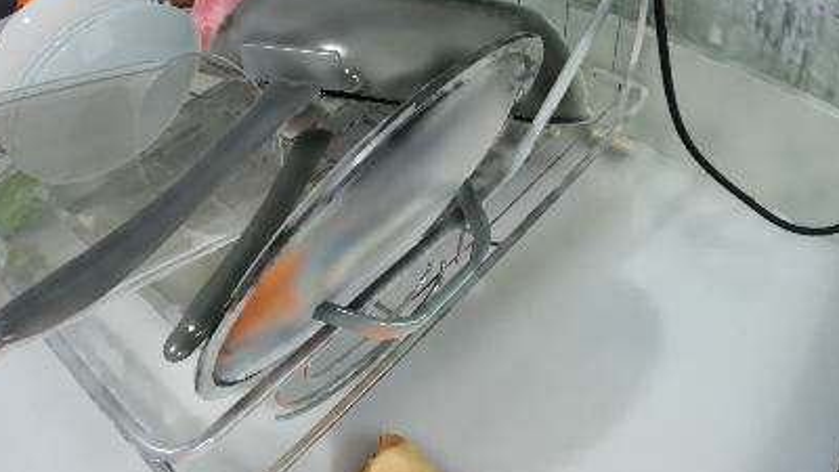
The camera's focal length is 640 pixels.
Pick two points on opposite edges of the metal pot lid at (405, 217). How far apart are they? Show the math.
Real size ≈ 19.1 cm
Edge pixels: (227, 396), (526, 97)
Size in the image = sqrt((526 - 227)^2 + (396 - 97)^2) = 423 px
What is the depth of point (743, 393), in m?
0.337
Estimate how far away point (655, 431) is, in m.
0.328
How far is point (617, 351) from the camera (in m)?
0.368
